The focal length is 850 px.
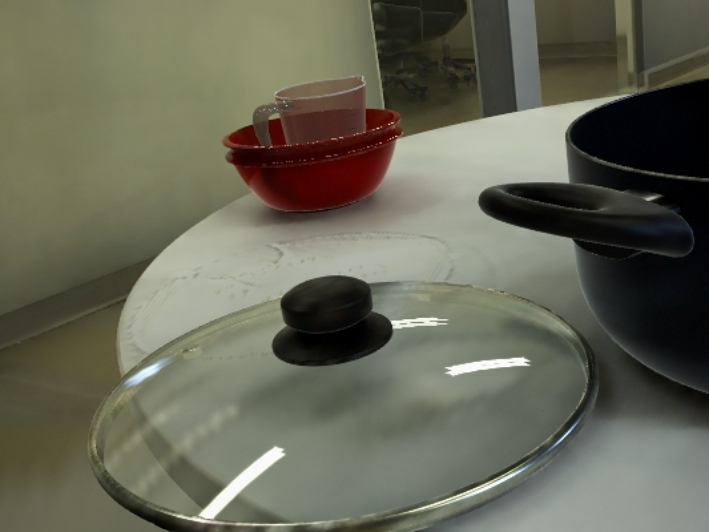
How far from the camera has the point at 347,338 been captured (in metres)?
0.40

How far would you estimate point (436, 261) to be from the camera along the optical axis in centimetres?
59.7

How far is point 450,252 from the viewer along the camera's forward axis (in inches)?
24.06

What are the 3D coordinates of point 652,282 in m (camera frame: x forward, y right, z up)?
(0.360, 0.124, -0.007)

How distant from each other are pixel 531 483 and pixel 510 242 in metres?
0.29

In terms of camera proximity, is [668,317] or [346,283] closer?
[668,317]

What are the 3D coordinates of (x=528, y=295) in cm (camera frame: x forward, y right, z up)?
(51.7, 10.5, -1.8)

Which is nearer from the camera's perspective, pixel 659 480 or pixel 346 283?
pixel 659 480

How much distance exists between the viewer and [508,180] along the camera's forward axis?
0.77 m

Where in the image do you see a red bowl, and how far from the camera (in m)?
(294,186), 0.725 m

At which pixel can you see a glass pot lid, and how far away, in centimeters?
(397, 448), 33.8 centimeters

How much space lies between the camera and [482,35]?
1328 mm

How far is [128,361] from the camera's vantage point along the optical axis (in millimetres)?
512

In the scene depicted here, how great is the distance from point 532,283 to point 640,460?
0.657ft

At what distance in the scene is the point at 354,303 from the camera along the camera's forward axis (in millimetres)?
397

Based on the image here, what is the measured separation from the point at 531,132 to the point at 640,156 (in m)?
0.44

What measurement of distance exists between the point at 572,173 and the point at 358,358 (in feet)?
0.44

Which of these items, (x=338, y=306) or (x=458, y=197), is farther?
(x=458, y=197)

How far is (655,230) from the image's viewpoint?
297mm
